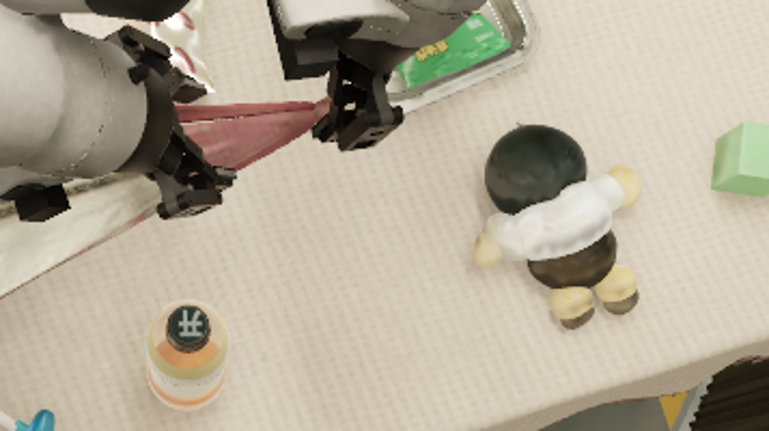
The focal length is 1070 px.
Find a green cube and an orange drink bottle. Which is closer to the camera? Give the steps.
Green cube: pixel (763, 169), depth ≈ 97.0 cm
Orange drink bottle: pixel (173, 386), depth ≈ 82.4 cm
Comparison: 82.4 < 97.0
Answer: orange drink bottle
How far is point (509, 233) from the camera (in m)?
0.946
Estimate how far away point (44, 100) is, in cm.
57.1
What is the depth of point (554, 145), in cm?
92.6
